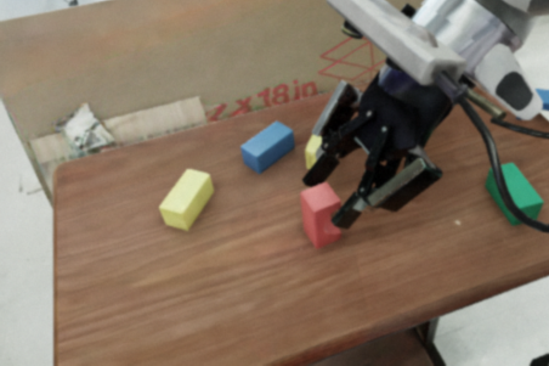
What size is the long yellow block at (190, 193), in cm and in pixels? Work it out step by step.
True size ≈ 6.7 cm
Opposite edges: (169, 224), (205, 172)
Size in pixels = √((205 - 169)² + (224 - 172)²) = 63 px
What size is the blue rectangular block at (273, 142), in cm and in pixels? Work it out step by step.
True size ≈ 6.8 cm
Opposite edges: (245, 164), (291, 129)
Size in pixels = √((291 - 245)² + (164 - 129)²) = 58 px
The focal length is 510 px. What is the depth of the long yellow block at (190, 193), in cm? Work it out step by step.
Depth = focal length × true size / size in pixels = 510 × 6.7 / 63 = 54.2 cm
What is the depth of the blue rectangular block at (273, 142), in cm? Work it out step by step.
Depth = focal length × true size / size in pixels = 510 × 6.8 / 58 = 59.8 cm
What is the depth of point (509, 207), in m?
0.307
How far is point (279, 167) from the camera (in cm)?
60.7
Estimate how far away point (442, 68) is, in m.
0.338
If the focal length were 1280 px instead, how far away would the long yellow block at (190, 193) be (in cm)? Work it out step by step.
Depth = focal length × true size / size in pixels = 1280 × 6.7 / 63 = 136.1 cm
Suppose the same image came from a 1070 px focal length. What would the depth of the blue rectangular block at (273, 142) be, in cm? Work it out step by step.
Depth = focal length × true size / size in pixels = 1070 × 6.8 / 58 = 125.4 cm
